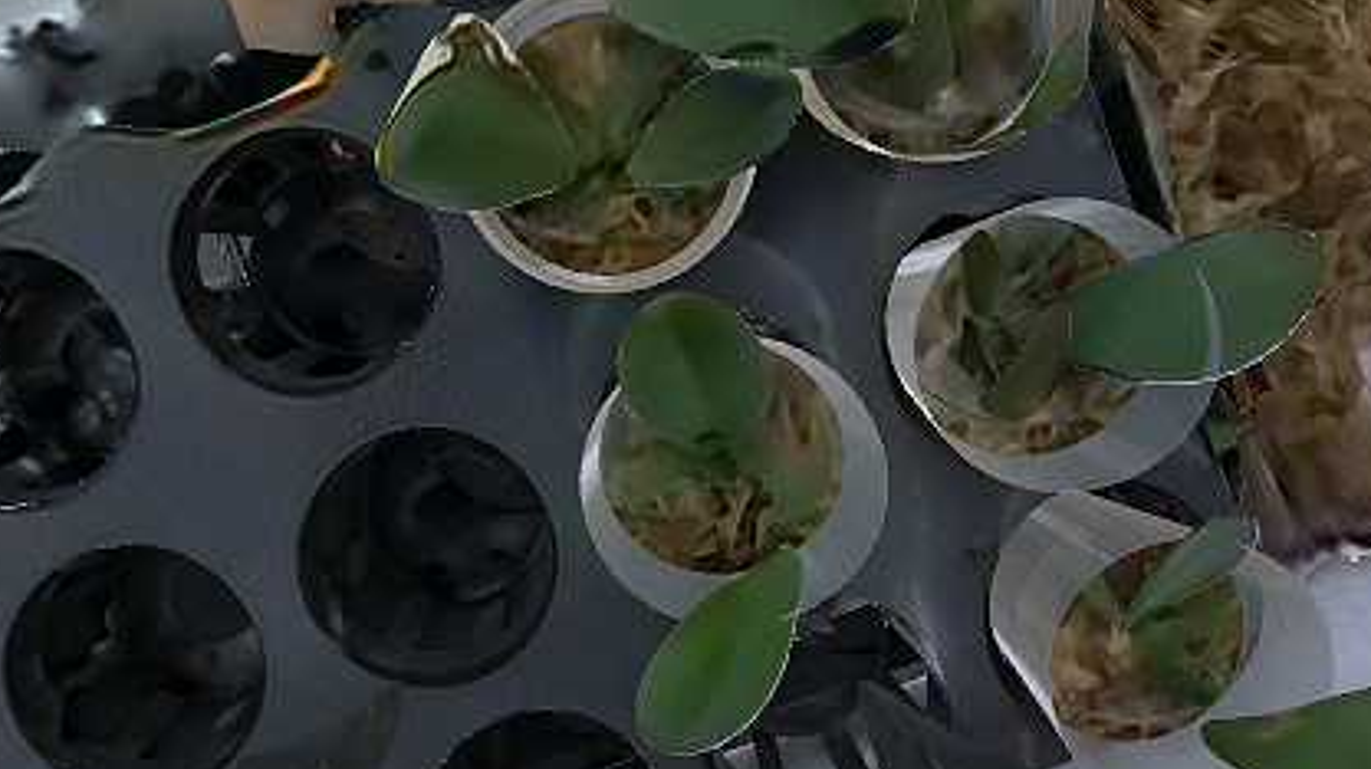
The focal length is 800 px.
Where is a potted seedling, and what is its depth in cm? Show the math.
Position in the image: (701, 419)
Edges: (582, 466), (818, 601)
Size in the image = √((818 − 582)² + (601 − 466)²) = 272 px
Actual size ≈ 7.1 cm
Depth = focal length × actual size / size in the image = 800 × 7.1 / 272 = 20.9 cm
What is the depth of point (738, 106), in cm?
19.2
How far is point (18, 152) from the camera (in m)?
0.263
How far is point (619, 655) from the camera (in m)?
0.233
